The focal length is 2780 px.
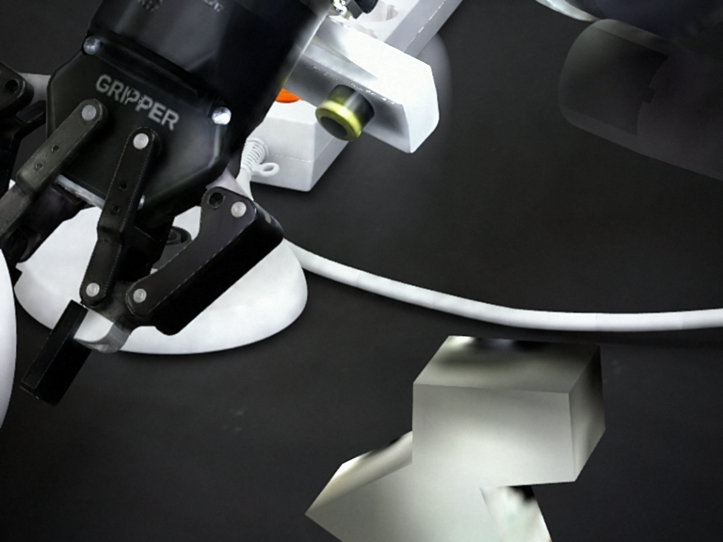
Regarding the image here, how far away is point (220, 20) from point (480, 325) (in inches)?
12.83

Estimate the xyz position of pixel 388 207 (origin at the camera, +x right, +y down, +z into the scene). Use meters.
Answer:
(0.014, -0.032, 1.406)

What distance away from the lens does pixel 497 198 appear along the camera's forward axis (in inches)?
56.13

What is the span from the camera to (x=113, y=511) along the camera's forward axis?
1.12m

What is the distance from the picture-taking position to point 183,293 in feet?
3.30

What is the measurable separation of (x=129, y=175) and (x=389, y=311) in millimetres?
304

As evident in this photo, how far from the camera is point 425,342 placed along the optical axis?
50.17 inches

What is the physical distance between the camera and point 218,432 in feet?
3.89

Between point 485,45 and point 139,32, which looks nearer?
point 139,32

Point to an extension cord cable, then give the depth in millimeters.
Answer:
(530, 321), 1288 millimeters

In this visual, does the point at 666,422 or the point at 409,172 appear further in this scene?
the point at 409,172

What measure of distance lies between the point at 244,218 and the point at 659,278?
1.311 feet

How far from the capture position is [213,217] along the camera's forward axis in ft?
3.30

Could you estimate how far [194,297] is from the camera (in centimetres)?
101.4

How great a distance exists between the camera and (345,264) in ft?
4.40

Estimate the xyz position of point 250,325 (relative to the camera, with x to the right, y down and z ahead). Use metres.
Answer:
(-0.050, 0.024, 1.256)

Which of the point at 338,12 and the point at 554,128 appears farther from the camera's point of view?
the point at 554,128

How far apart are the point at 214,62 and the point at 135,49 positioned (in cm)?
2.9
